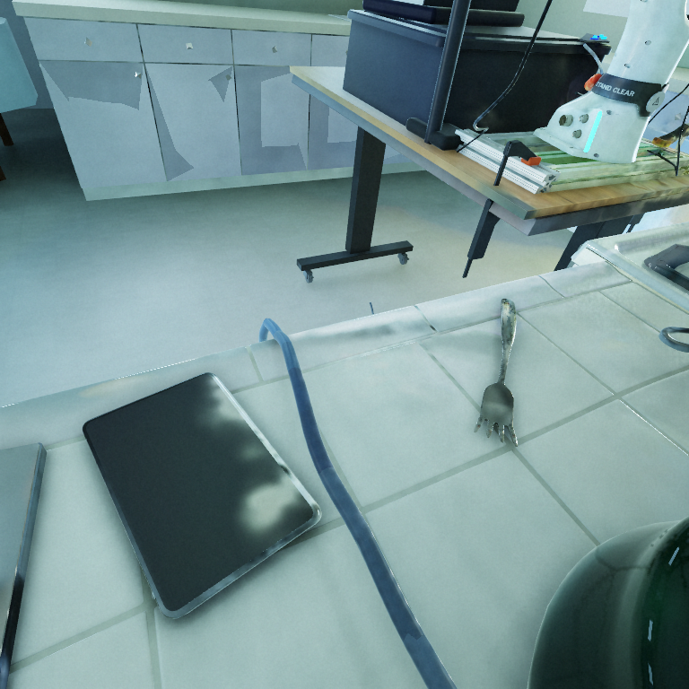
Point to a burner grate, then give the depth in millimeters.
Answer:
[661, 261], 467 millimeters

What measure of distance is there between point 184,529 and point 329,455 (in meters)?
0.088

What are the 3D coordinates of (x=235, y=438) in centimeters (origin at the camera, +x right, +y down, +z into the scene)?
(-6.4, 5.5, 24.0)

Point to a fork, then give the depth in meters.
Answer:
(495, 404), 0.289 meters

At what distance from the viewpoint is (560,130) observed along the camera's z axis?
0.915 metres

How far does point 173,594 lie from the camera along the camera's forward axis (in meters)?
0.179

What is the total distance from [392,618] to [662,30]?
1020mm

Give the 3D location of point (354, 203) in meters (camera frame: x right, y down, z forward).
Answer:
(0.046, -0.632, 1.836)

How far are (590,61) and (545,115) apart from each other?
157 millimetres

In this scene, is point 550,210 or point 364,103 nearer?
point 550,210

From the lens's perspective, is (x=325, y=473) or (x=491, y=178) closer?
(x=325, y=473)

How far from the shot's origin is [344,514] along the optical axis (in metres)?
0.170

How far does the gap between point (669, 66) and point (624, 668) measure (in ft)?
3.338

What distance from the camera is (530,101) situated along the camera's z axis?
1064mm

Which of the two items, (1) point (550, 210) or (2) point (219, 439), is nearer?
(2) point (219, 439)

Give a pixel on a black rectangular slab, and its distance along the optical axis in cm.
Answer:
(201, 446), 23.4 cm

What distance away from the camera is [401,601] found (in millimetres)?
145

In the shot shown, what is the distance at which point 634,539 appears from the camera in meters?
0.171

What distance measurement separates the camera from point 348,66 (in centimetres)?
124.2

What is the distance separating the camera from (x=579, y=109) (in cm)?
86.2
